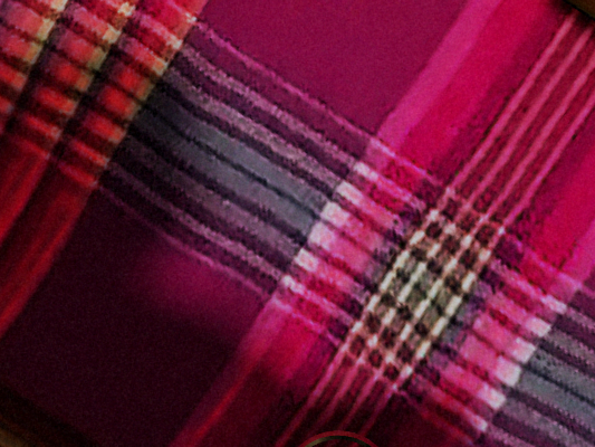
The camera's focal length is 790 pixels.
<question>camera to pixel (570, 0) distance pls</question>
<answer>12.8 centimetres</answer>
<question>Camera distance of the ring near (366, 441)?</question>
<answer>13.9 centimetres</answer>
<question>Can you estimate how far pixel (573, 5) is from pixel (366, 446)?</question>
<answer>8.2 centimetres</answer>
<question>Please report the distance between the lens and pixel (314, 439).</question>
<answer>13.9 centimetres</answer>
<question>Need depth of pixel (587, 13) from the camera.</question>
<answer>12.9 centimetres</answer>
